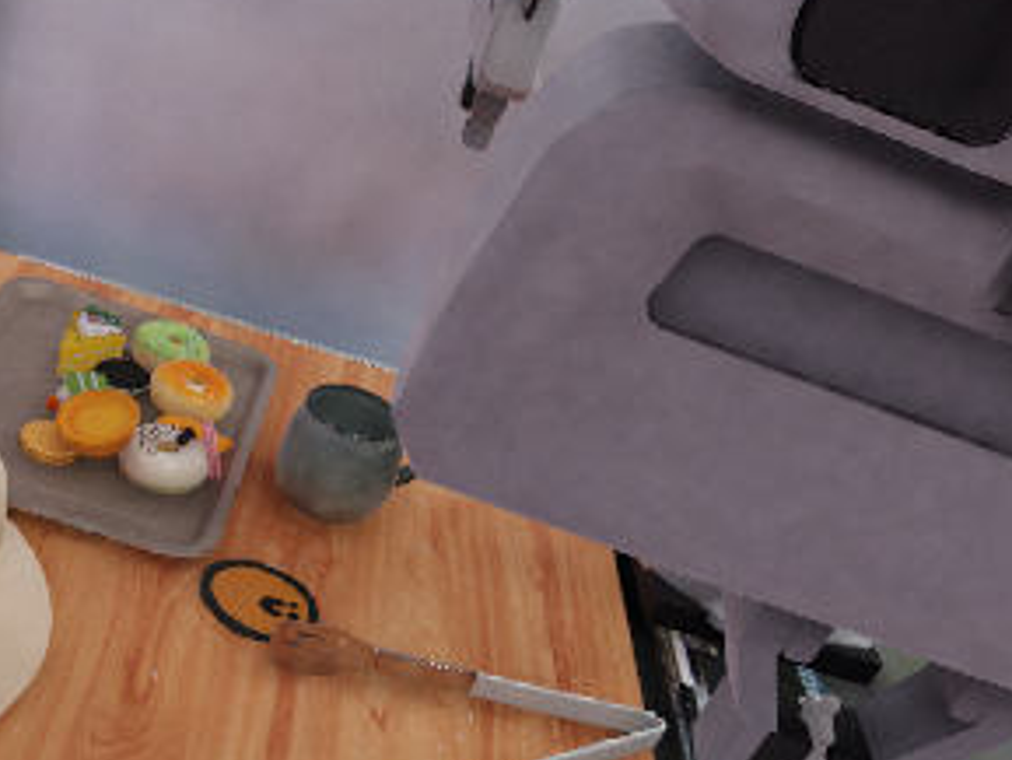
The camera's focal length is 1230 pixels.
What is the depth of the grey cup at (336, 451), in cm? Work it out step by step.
Real span ≈ 9.9 cm
Edge pixels: (297, 406), (381, 503)
Span in the image = √((381 − 297)² + (503 − 406)²) = 128 px
Distance = focal length × real span / span in the image = 1230 × 9.9 / 128 = 95.1 cm
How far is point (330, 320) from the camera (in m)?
1.29
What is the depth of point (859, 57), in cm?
14.5
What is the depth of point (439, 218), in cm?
122.4
